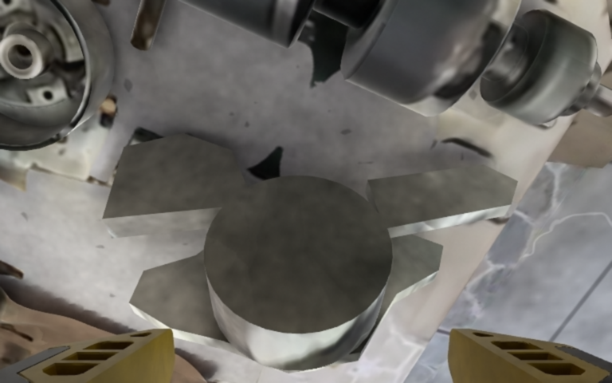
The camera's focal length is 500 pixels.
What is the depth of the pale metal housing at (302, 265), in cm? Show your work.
Physical size ~ 7.8 cm
Opposite edges: (292, 372), (312, 176)
Size in pixels = sqrt((312 - 292)**2 + (372 - 176)**2) = 197 px
Distance from the camera = focal length * physical size / size in pixels = 500 * 7.8 / 197 = 19.8 cm
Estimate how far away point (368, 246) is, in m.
0.19
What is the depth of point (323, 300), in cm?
17.7
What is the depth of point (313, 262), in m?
0.19
